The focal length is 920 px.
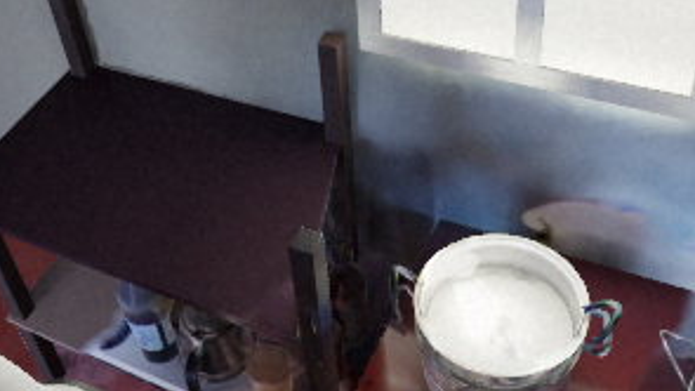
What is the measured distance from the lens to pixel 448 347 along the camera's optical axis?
143.9 cm

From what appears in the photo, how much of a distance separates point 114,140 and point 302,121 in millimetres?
358

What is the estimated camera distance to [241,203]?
159.6 centimetres

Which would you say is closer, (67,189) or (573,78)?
(573,78)

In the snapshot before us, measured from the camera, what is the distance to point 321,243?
4.067ft

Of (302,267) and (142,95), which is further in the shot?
(142,95)

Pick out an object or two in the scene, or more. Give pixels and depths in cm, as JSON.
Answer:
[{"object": "metal steamer pot", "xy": [507, 319], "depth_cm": 146.6}]

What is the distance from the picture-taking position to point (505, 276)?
1522 millimetres

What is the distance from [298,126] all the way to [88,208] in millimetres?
407

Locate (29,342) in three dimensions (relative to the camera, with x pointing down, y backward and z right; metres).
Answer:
(0.314, -1.991, -0.682)

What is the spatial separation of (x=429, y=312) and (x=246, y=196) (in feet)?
1.235

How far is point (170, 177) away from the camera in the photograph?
165.1cm

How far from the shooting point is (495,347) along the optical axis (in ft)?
4.702

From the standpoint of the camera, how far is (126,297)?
5.532 ft

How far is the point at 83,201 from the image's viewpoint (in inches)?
64.03

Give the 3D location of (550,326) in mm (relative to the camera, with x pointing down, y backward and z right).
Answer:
(199, -1452, 311)

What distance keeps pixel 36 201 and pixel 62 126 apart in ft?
0.647

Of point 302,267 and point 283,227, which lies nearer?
point 302,267
